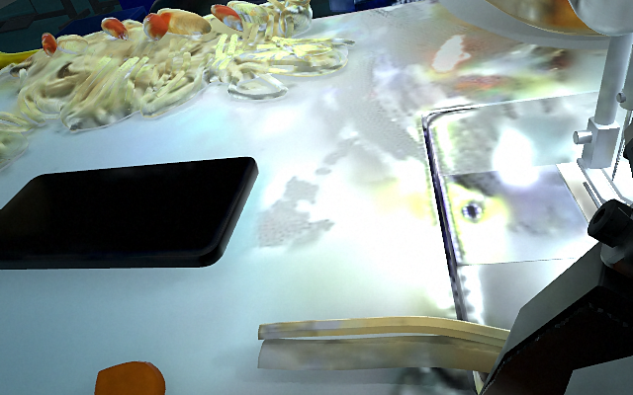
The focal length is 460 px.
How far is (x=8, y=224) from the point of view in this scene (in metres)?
0.250

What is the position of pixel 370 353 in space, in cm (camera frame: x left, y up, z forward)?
(-1.8, -5.3, 15.7)

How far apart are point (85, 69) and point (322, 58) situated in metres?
0.215

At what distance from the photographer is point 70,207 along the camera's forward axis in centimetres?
24.8

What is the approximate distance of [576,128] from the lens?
0.787ft

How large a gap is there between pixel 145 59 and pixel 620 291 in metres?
0.396

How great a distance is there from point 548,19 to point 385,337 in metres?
0.237

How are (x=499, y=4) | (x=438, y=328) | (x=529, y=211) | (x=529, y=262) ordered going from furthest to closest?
1. (x=499, y=4)
2. (x=529, y=211)
3. (x=529, y=262)
4. (x=438, y=328)

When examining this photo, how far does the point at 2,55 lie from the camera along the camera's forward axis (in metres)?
0.517

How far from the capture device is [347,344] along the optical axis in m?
0.161

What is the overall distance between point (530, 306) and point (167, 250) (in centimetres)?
15.8

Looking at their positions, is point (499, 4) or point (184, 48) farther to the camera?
point (184, 48)

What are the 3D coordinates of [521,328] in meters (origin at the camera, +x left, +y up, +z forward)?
(-0.035, -0.022, 0.079)

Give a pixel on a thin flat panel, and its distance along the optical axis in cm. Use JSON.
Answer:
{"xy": [540, 229], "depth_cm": 19.1}

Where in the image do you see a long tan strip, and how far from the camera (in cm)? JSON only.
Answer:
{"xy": [467, 340], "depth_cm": 15.4}

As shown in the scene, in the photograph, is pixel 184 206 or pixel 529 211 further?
pixel 184 206

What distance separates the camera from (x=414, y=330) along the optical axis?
157mm

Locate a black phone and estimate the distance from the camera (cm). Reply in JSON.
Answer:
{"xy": [107, 207], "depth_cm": 23.9}

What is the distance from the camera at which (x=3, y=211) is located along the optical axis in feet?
0.859

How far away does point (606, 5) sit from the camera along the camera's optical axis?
0.119m
